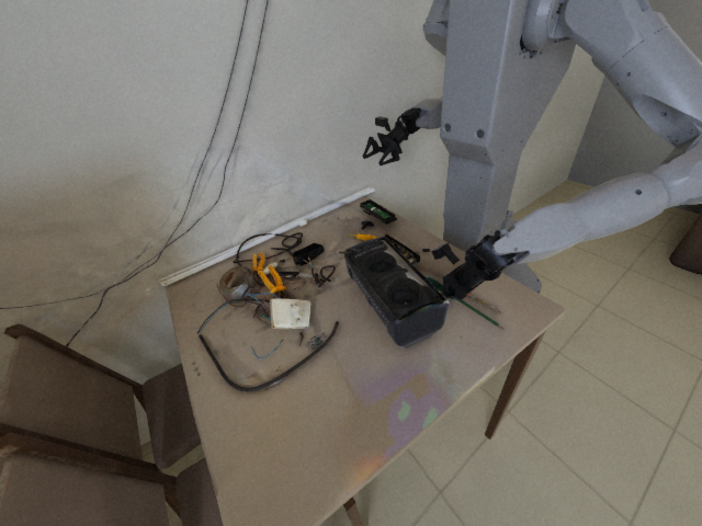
Query: Has the black plastic casing @ (x=317, y=249) got more than 200 cm of space between it and the camera?
Result: No
Query: Determine the distance from the black plastic casing @ (x=317, y=249) to the white cable trunking strip @ (x=215, y=260). [centimetres]
Result: 37.7 cm
Query: is the yellow pliers @ (x=280, y=287) more distant from the lens than the black rectangular panel @ (x=385, y=271)
Result: Yes
Query: closer to camera: the black speaker box @ (x=433, y=317) or the white cable trunking strip @ (x=215, y=260)?
Result: The black speaker box
Query: need distance the black speaker box @ (x=433, y=317) to the black rectangular panel @ (x=385, y=271)
[centimetres]
Result: 16.5 cm
Query: For the log: distance between the yellow pliers @ (x=280, y=287) and the surface at (x=3, y=374)? [centimetres]
Result: 92.6 cm
Query: The surface at (x=3, y=374) vs the surface at (x=459, y=411): is the first one nearer the camera?
Result: Yes
